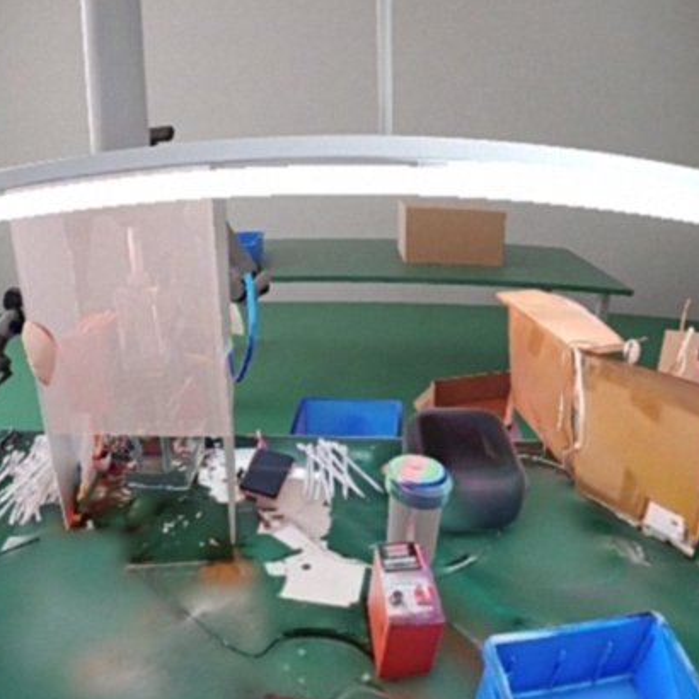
> Depth check: which is nearer the camera, the spot at pixel (384, 62) or the blue crate seen at (629, 653)?
spot at pixel (384, 62)
> Does the small red box seen at (403, 606) lie beyond 50 cm of the camera?
Yes
> How far is it from the tall translucent box seen at (128, 270) over to the blue crate seen at (629, 653)? Report lengths in centimetres. A rough figure will do. Digits only.
83
> Pick the nearer of the spot at pixel (684, 592) and the spot at pixel (466, 694).
spot at pixel (466, 694)
> please estimate depth for the tall translucent box seen at (128, 270)
Report lengths in centimetres. A rough figure will do. Digits only.
74
